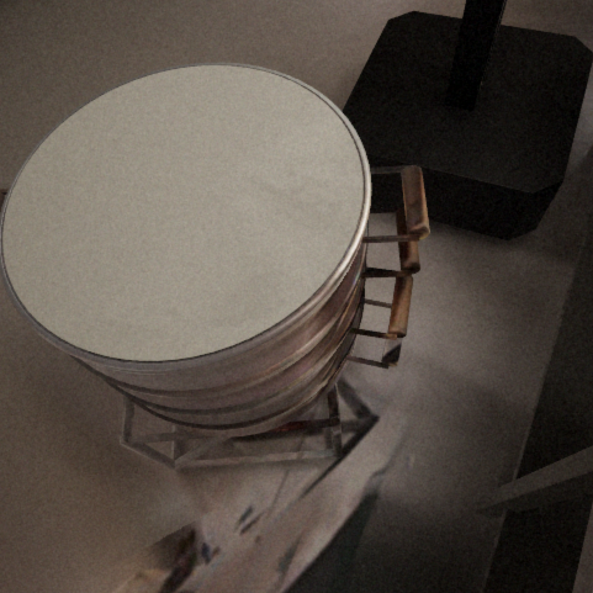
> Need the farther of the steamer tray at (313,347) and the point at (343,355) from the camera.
point at (343,355)
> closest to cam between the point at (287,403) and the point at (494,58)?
point at (287,403)
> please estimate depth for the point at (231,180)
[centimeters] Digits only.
68.0
